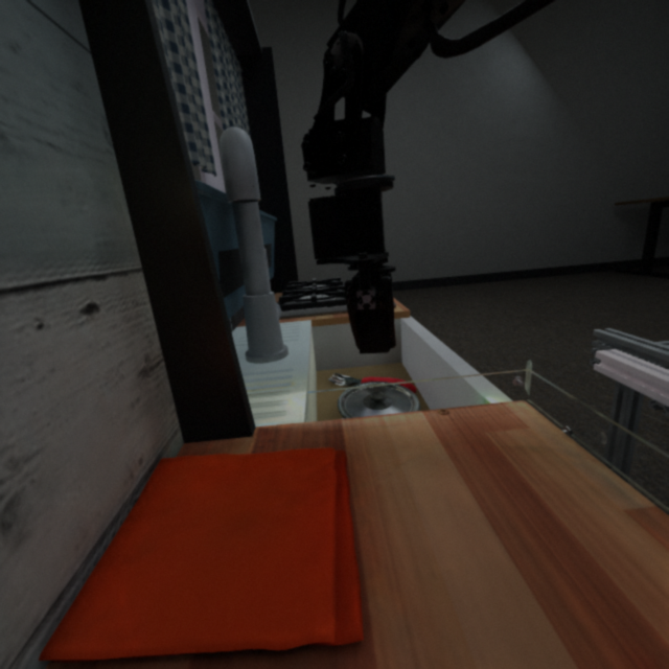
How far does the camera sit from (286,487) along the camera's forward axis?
17.4cm

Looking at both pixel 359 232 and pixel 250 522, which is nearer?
pixel 250 522

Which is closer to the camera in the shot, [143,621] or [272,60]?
[143,621]

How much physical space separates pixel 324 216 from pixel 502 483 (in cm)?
18.2

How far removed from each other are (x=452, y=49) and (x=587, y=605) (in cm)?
23.4

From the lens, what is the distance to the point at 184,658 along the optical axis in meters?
0.111

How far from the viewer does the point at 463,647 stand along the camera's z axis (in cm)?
10.8

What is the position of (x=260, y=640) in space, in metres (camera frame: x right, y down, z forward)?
(-0.023, 0.097, 0.108)

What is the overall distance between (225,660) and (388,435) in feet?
0.454

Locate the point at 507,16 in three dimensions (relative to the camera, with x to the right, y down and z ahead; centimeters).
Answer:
(7.5, -13.9, 14.9)

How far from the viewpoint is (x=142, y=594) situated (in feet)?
0.413

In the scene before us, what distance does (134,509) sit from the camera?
0.167 m

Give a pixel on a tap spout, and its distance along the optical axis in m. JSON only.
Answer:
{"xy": [254, 262], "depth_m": 0.356}

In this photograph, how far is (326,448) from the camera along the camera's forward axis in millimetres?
202

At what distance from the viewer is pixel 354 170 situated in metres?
0.210

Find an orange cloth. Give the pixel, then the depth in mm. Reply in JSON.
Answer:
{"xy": [231, 531], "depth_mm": 150}

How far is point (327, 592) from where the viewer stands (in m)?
0.121

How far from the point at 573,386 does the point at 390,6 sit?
1.540 metres

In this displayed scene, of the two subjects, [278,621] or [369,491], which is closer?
[278,621]
